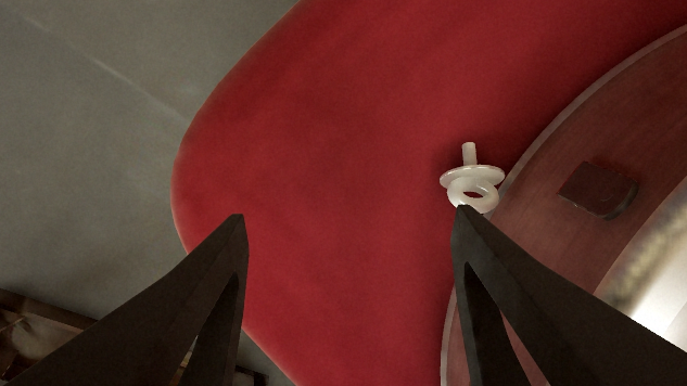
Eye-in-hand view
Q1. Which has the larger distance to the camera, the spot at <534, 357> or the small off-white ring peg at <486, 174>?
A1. Given the spot at <534, 357> and the small off-white ring peg at <486, 174>, the farther one from the lens is the small off-white ring peg at <486, 174>.

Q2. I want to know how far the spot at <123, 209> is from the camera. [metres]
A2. The spot at <123, 209> appears at a camera distance of 0.656 metres.

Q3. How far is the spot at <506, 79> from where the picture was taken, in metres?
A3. From where the picture was taken, the spot at <506, 79> is about 0.213 metres away.

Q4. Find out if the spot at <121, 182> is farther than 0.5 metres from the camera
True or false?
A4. true

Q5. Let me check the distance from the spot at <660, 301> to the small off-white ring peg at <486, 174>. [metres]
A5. Going straight from the spot at <660, 301> to the small off-white ring peg at <486, 174> covers 0.083 metres.

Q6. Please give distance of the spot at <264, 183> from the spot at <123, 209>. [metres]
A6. distance from the spot at <264, 183> to the spot at <123, 209> is roughly 0.511 metres

